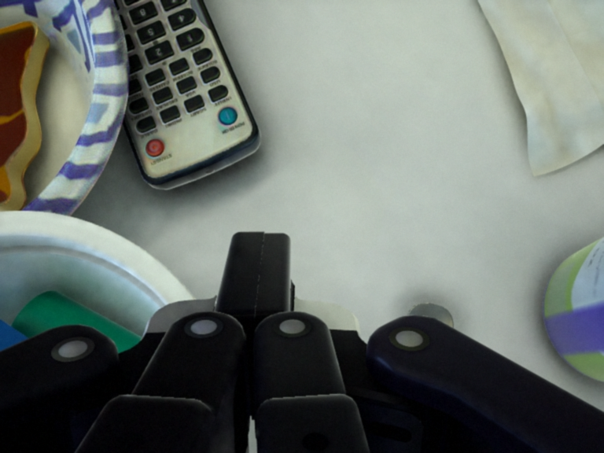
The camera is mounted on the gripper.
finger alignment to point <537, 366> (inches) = right: 4, down: 3
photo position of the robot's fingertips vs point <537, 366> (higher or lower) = higher
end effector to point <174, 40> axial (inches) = 6
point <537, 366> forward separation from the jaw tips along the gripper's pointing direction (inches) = 3
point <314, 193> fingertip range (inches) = 5
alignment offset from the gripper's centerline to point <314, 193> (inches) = right: 1, down: 1
